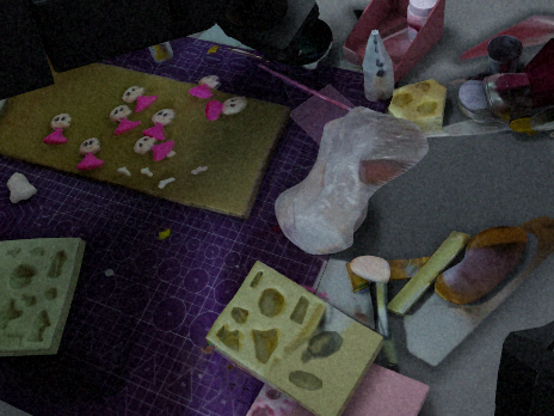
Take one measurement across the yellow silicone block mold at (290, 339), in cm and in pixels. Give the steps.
Physical span ≈ 12.9 cm
Edges: (229, 302), (361, 382)
Span in pixels = √((361 − 229)² + (382 − 302)²) = 154 px
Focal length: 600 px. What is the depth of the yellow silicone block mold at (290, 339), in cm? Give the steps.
Distance from the camera = focal length × physical span ÷ span in pixels = 600 × 12.9 ÷ 154 = 50.3 cm
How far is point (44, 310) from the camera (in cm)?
56.4
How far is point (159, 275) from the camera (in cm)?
58.7
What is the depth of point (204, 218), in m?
0.619
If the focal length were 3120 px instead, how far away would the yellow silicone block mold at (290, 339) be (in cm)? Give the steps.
Distance from the camera = focal length × physical span ÷ span in pixels = 3120 × 12.9 ÷ 154 = 261.4 cm
